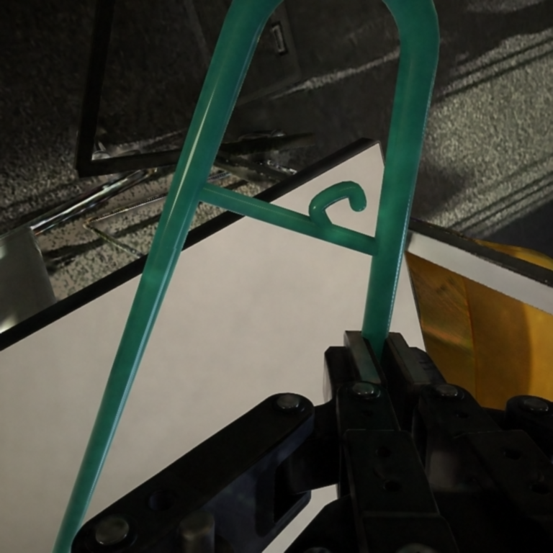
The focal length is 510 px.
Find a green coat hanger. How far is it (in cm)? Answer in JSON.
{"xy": [214, 113], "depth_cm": 11.2}
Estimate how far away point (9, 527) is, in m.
0.413
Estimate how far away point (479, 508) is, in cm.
8.6
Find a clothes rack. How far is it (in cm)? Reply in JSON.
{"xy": [480, 258], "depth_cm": 43.5}
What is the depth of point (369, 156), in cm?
45.8
